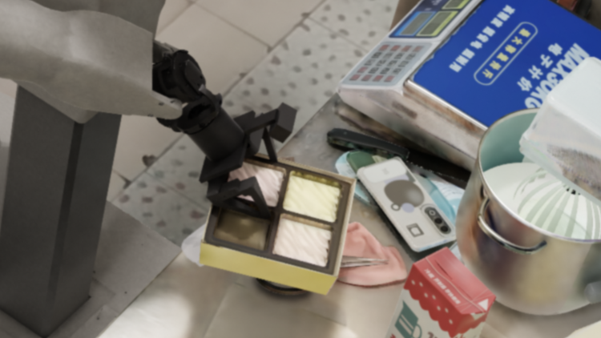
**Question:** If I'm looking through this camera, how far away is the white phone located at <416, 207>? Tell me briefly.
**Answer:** The white phone located at <416, 207> sits 2.78 m from the camera.

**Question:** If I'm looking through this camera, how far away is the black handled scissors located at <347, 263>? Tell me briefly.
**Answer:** The black handled scissors located at <347, 263> sits 2.70 m from the camera.

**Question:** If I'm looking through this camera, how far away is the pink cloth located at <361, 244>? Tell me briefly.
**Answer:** The pink cloth located at <361, 244> sits 2.72 m from the camera.

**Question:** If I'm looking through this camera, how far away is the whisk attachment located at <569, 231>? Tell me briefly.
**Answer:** The whisk attachment located at <569, 231> sits 2.58 m from the camera.

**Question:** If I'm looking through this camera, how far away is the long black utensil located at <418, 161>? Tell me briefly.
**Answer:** The long black utensil located at <418, 161> sits 2.86 m from the camera.

